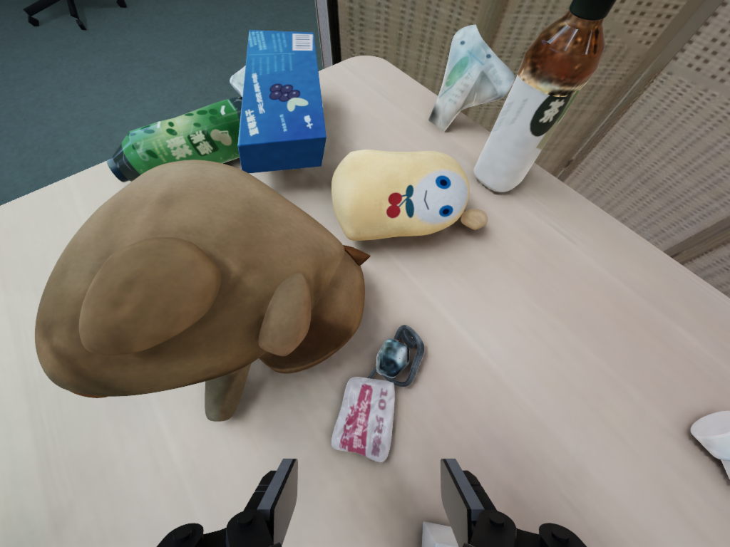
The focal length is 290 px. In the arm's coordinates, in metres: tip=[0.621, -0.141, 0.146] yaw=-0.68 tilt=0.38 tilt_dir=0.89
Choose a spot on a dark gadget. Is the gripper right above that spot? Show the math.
Dark gadget: pixel (391, 362)
Where the gripper would land: (367, 451)
Error right in the image ≈ 0.023 m
Error up in the image ≈ 0.072 m
Image right, in the arm's axes = (cos(yaw), sin(yaw)) = (cos(-0.68), sin(-0.68)) = (0.778, -0.629)
Image up, in the arm's axes = (-sin(yaw), cos(yaw)) = (0.629, 0.778)
Move = error right × image right + error up × image up = 0.023 × (0.778, -0.629) + 0.072 × (0.629, 0.778) = (0.063, 0.042) m
Goal = tip + move = (0.621, -0.141) + (0.063, 0.042) = (0.684, -0.099) m
Distance to move = √(0.063² + 0.042²) = 0.076 m
Lined up (within 0.02 m)? 0.076 ≥ 0.02, so no
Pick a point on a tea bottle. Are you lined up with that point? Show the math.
Tea bottle: pixel (569, 59)
Where the gripper would land: (367, 451)
Error right in the image ≈ 0.173 m
Error up in the image ≈ 0.302 m
Image right, in the arm's axes = (cos(yaw), sin(yaw)) = (cos(-0.68), sin(-0.68)) = (0.778, -0.629)
Image up, in the arm's axes = (-sin(yaw), cos(yaw)) = (0.629, 0.778)
Move = error right × image right + error up × image up = 0.173 × (0.778, -0.629) + 0.302 × (0.629, 0.778) = (0.325, 0.126) m
Goal = tip + move = (0.621, -0.141) + (0.325, 0.126) = (0.946, -0.015) m
Distance to move = √(0.325² + 0.126²) = 0.349 m
Lined up (within 0.02 m)? 0.349 ≥ 0.02, so no
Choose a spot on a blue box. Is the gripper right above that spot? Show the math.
Blue box: pixel (280, 140)
Where the gripper would land: (367, 451)
Error right in the image ≈ -0.092 m
Error up in the image ≈ 0.290 m
Image right, in the arm's axes = (cos(yaw), sin(yaw)) = (cos(-0.68), sin(-0.68)) = (0.778, -0.629)
Image up, in the arm's axes = (-sin(yaw), cos(yaw)) = (0.629, 0.778)
Move = error right × image right + error up × image up = -0.092 × (0.778, -0.629) + 0.290 × (0.629, 0.778) = (0.111, 0.283) m
Goal = tip + move = (0.621, -0.141) + (0.111, 0.283) = (0.732, 0.142) m
Distance to move = √(0.111² + 0.283²) = 0.304 m
Lined up (within 0.02 m)? 0.304 ≥ 0.02, so no
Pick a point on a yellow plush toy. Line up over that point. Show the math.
Yellow plush toy: pixel (405, 188)
Where the gripper would land: (367, 451)
Error right in the image ≈ 0.041 m
Error up in the image ≈ 0.242 m
Image right, in the arm's axes = (cos(yaw), sin(yaw)) = (cos(-0.68), sin(-0.68)) = (0.778, -0.629)
Image up, in the arm's axes = (-sin(yaw), cos(yaw)) = (0.629, 0.778)
Move = error right × image right + error up × image up = 0.041 × (0.778, -0.629) + 0.242 × (0.629, 0.778) = (0.184, 0.162) m
Goal = tip + move = (0.621, -0.141) + (0.184, 0.162) = (0.805, 0.021) m
Distance to move = √(0.184² + 0.162²) = 0.245 m
Already lined up (within 0.02 m)? 0.245 ≥ 0.02, so no
